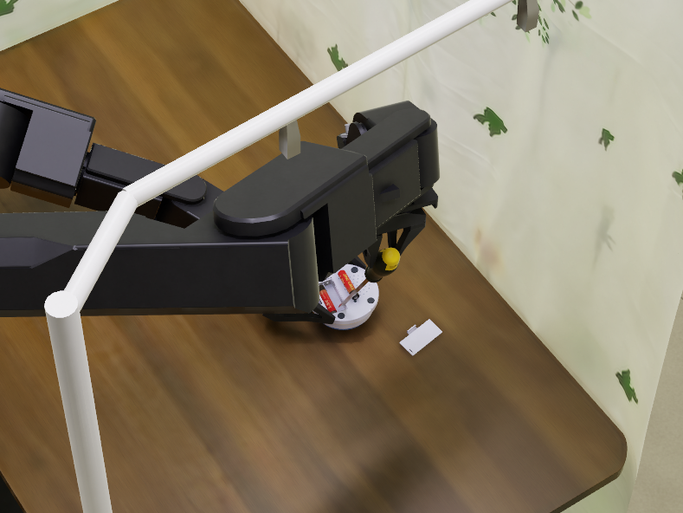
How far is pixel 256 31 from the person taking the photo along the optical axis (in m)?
2.495

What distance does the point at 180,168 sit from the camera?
41.67 inches

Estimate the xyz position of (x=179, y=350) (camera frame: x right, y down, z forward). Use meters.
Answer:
(-0.200, 0.116, 2.151)

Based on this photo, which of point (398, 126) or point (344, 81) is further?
point (398, 126)

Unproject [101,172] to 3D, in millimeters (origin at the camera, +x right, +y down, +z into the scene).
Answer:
(-292, -103, 2115)

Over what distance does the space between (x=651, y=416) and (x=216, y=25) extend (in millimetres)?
1053

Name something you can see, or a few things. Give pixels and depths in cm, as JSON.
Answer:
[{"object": "white battery cover", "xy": [427, 331], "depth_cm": 217.3}]

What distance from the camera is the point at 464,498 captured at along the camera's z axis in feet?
6.664

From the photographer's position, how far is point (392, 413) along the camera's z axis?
2101mm

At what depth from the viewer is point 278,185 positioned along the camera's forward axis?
159.8cm

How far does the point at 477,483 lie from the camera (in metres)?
2.044

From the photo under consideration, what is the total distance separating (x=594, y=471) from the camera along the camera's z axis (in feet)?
6.750

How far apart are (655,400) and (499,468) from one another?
1014mm

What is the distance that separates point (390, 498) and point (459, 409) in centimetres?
15.1

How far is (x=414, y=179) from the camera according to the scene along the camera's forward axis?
1.749 m

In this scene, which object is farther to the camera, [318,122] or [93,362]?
[318,122]

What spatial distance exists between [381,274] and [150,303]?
1.377 ft

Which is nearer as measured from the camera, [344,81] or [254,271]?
[344,81]
